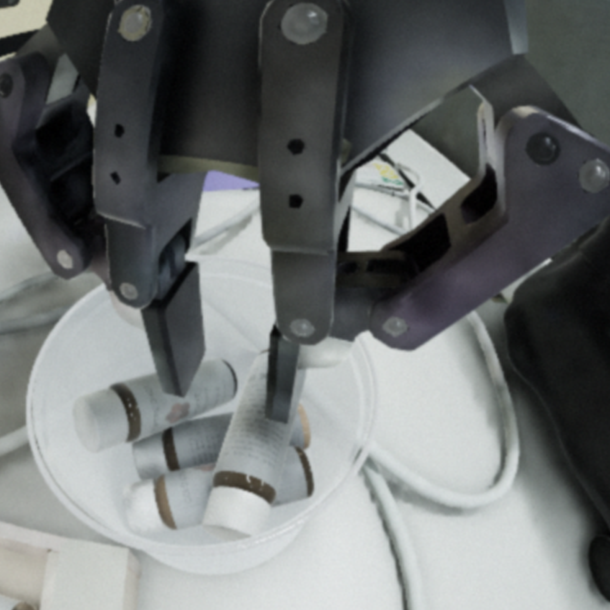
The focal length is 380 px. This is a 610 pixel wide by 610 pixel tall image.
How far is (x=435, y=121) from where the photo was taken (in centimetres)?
74.6

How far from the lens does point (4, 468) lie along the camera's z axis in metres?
0.138

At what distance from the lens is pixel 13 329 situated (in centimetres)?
20.0

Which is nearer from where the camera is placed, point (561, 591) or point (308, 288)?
point (308, 288)

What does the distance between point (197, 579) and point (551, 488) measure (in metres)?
0.200

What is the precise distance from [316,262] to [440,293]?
23mm

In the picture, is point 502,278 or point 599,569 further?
point 599,569

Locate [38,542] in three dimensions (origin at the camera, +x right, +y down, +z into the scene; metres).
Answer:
(-0.105, 0.076, 0.097)

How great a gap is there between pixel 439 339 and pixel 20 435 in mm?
256

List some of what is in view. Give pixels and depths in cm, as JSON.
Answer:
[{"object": "small bottle", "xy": [141, 417], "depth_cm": 12.7}, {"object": "light grey cable", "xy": [41, 318], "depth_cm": 20.6}]

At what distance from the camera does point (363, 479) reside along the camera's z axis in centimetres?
16.5

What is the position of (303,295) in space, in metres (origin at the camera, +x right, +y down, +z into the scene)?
(0.000, -0.002, 0.074)

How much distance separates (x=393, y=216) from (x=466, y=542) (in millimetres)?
329

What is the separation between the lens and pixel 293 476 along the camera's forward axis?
138 mm

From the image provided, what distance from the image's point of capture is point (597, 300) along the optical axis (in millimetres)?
174

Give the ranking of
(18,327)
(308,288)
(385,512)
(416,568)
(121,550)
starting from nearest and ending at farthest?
(308,288), (121,550), (416,568), (385,512), (18,327)

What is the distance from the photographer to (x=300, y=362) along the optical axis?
0.312 feet

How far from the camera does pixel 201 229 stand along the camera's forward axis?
1.032 ft
